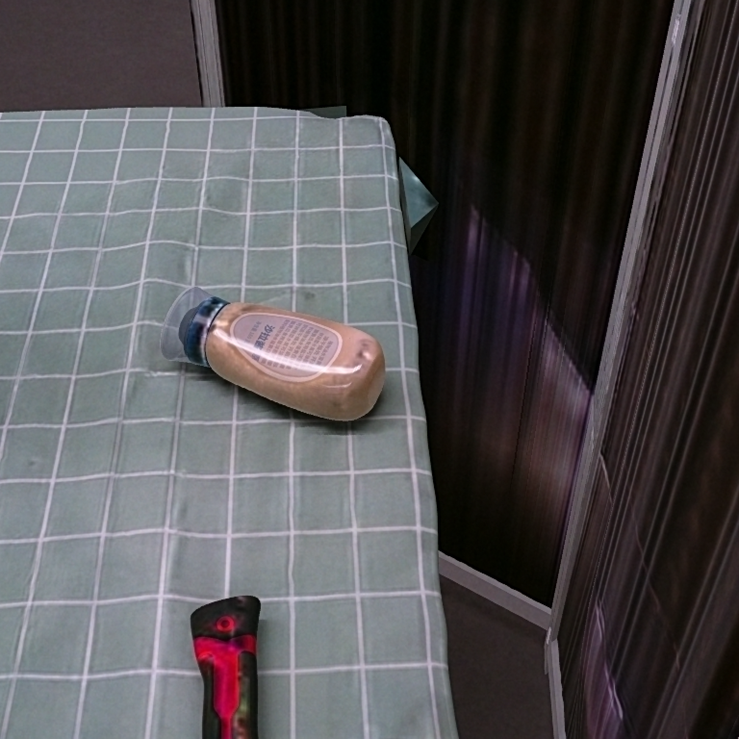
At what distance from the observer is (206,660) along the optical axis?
62.2 centimetres

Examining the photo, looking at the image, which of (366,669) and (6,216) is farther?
(6,216)

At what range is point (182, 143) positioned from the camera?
1.02 m

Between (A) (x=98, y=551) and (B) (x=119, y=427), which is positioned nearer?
(A) (x=98, y=551)

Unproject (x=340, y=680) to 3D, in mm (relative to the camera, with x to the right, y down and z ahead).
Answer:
(-16, 172, 638)

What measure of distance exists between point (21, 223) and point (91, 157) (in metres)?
0.10

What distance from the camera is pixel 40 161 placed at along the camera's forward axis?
3.275 feet

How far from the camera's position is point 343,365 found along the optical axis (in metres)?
0.75

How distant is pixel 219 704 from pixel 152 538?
13.4 centimetres

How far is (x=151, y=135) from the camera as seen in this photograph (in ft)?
3.37

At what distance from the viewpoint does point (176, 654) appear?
2.123ft

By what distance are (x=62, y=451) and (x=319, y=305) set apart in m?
0.22

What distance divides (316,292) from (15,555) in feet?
0.99

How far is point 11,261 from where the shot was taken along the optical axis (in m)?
0.90

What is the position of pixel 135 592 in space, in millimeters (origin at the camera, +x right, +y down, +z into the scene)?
(-137, 130, 673)

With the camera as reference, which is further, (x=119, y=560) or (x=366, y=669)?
(x=119, y=560)

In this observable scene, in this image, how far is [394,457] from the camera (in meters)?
0.76

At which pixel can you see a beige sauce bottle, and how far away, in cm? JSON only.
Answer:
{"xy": [249, 354], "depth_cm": 76.9}
